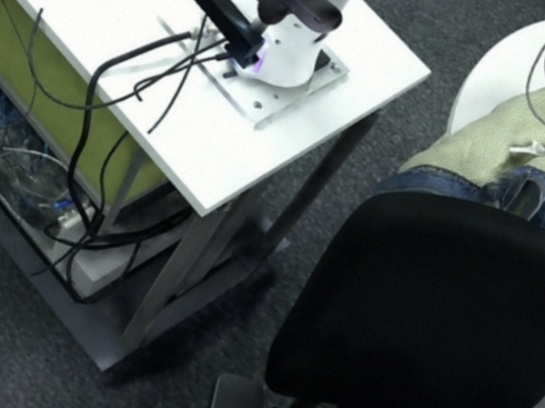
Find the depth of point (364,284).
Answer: 1.38 m
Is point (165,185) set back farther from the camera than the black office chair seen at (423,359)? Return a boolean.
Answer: true
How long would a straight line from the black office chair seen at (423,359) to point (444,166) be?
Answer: 0.34 m
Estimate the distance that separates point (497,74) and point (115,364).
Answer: 1.01 m
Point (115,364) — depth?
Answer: 2.07 m
